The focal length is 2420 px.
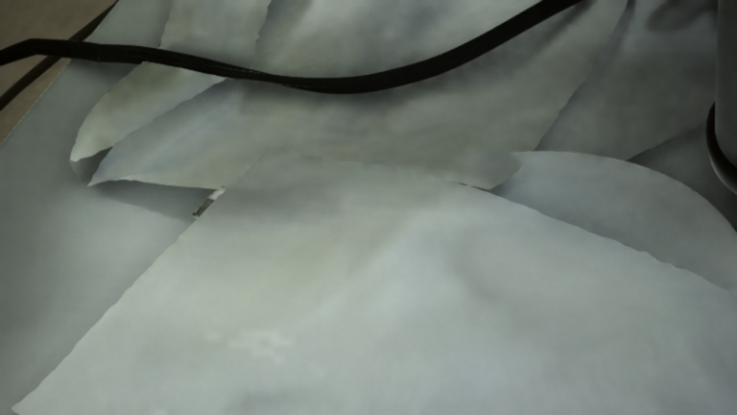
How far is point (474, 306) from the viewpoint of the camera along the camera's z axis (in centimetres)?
83.8

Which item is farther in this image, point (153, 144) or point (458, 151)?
point (153, 144)

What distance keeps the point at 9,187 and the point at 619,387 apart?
30.1cm

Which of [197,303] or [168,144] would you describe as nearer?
[197,303]

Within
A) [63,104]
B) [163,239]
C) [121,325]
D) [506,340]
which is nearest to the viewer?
[506,340]

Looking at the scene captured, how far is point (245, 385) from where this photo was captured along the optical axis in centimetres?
83.1

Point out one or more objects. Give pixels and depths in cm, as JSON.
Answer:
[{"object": "kettle power cord", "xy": [512, 26], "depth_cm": 99.7}]

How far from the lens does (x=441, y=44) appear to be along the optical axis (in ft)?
3.331

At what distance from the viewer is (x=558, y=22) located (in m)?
1.013

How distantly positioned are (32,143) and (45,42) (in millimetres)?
69

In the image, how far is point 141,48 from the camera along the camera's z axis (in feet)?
3.372

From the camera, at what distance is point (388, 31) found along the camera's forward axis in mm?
1016

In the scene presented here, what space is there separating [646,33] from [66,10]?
5.190 feet

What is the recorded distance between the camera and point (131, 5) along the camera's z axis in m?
1.083

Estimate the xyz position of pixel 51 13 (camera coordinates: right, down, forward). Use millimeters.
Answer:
(-330, -201, 2517)

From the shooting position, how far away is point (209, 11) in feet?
3.385

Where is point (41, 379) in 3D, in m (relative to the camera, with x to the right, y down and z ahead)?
(-0.120, 0.063, 0.887)

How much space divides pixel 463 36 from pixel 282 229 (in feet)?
0.544
